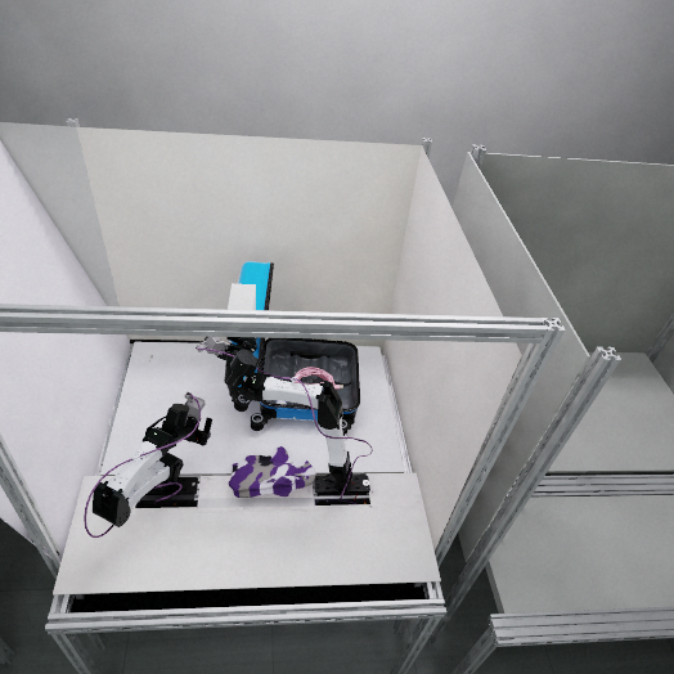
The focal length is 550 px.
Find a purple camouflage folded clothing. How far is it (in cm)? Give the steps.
Location: (259, 481)
Opposite edges: (230, 486), (309, 464)
Span in the image = √((309 - 230)² + (486 - 464)²) = 82 px
True span ≈ 30.3 cm
Depth = focal length · true span / span in the image = 550 · 30.3 / 82 = 203.2 cm
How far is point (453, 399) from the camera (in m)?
1.66
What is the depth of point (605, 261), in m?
2.35
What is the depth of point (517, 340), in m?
1.18
